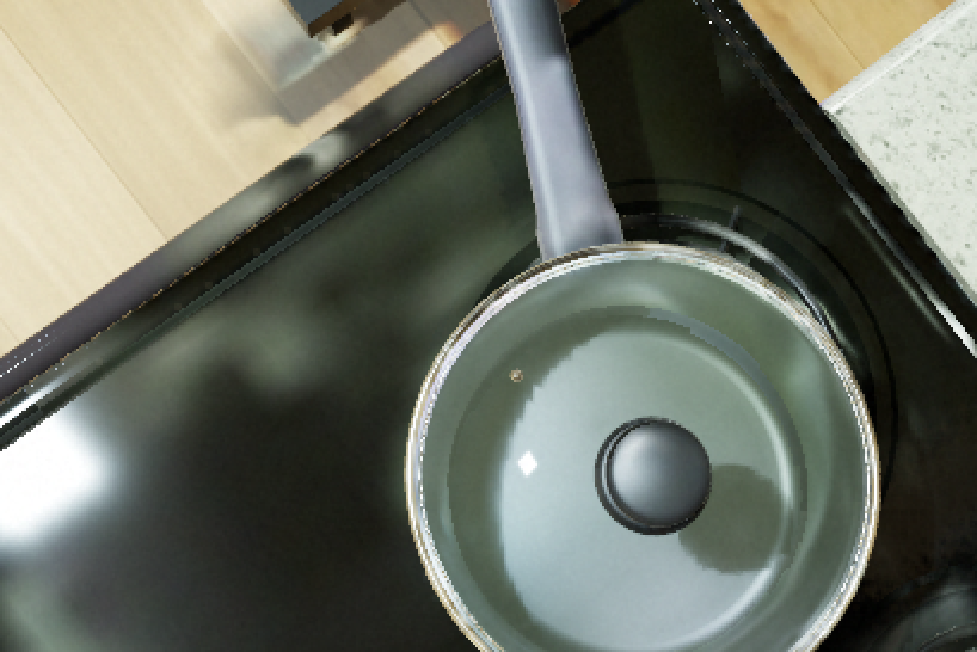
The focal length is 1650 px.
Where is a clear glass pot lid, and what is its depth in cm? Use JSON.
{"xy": [646, 438], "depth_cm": 63.9}
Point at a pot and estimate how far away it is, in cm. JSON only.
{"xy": [572, 194], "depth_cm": 69.9}
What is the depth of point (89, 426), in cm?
75.4
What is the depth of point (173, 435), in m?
0.758
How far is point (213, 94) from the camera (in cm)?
173.6
